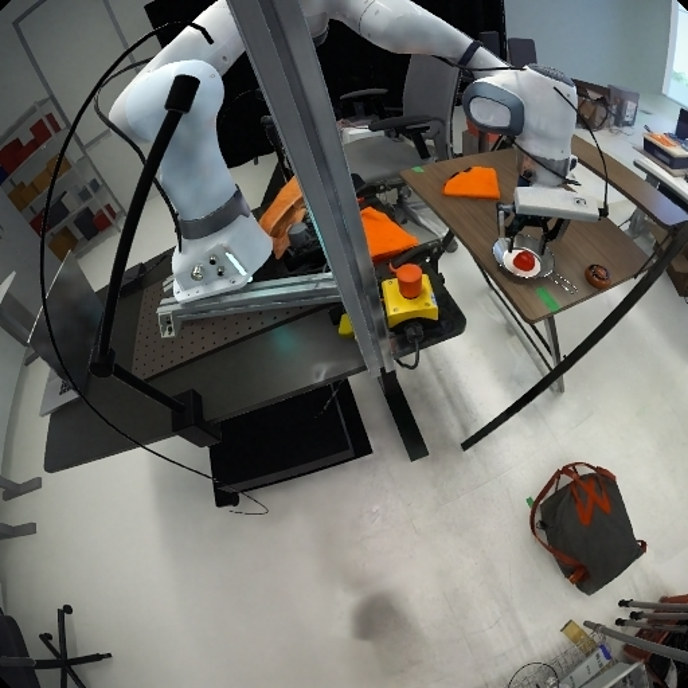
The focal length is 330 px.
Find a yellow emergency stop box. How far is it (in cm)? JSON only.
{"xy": [417, 304], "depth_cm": 47.9}
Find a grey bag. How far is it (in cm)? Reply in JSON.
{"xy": [587, 526], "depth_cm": 70.7}
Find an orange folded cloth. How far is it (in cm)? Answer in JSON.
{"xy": [483, 179], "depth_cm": 78.0}
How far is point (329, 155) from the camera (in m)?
0.212
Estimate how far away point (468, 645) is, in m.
0.701
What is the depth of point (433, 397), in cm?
123.5
